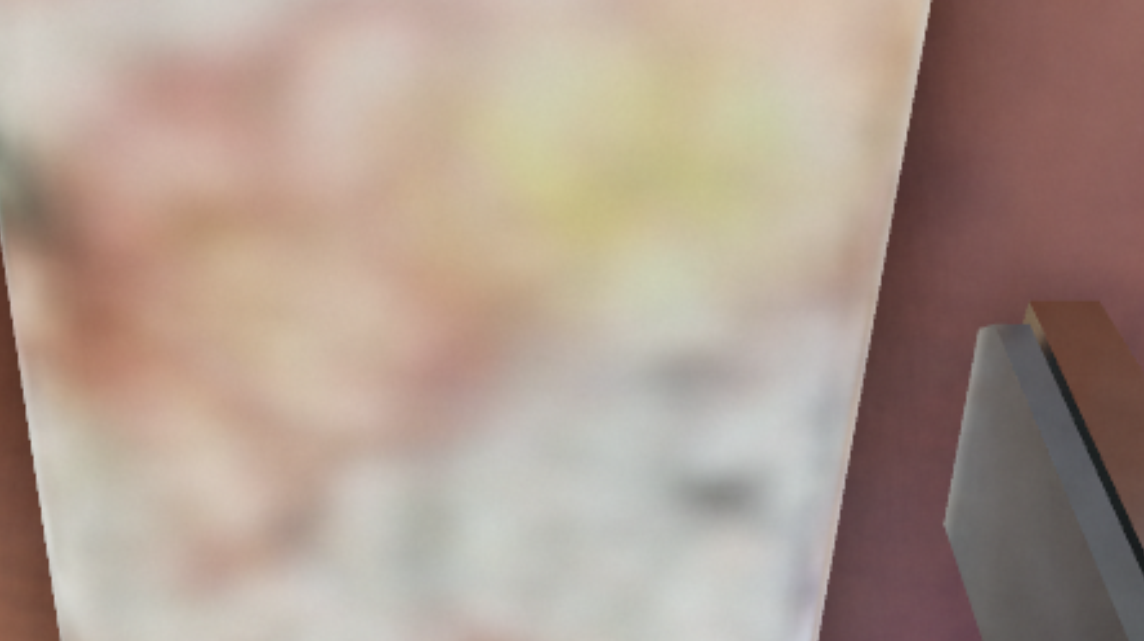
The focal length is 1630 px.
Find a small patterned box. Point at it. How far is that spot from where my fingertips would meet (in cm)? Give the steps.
Where the fingertips would meet: at (389, 411), depth ≈ 9.8 cm
Small patterned box: at (452, 294), depth ≈ 10.1 cm
Forward = object depth - fingertip depth = 10.1 - 9.8 = 0.3 cm
Right of the fingertips ≈ 0.4 cm
Down from the fingertips ≈ -0.7 cm
Distance = √(forward² + right² + down²) = √(0.3² + 0.4² + (-0.7)²) = 0.9 cm
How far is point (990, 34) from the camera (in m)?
0.113
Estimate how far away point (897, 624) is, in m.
0.142
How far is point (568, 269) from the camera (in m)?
0.100
